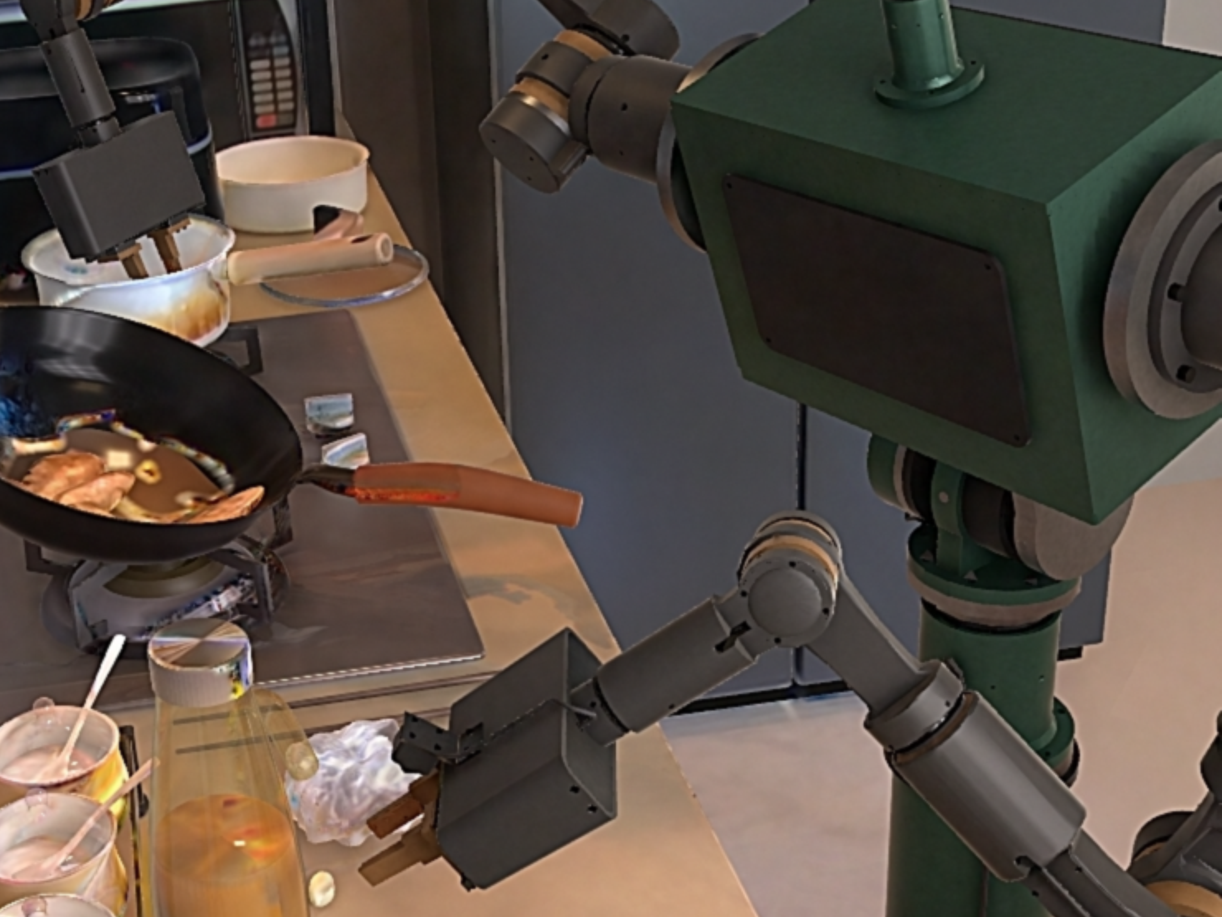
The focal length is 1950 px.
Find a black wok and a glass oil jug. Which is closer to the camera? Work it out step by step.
Black wok: at (33, 408), depth: about 154.6 cm
Glass oil jug: at (198, 817), depth: about 102.5 cm
Depths: 102.5 < 154.6
Closer: glass oil jug
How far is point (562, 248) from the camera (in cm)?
240.1
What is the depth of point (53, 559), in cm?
155.8
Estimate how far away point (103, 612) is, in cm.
143.8
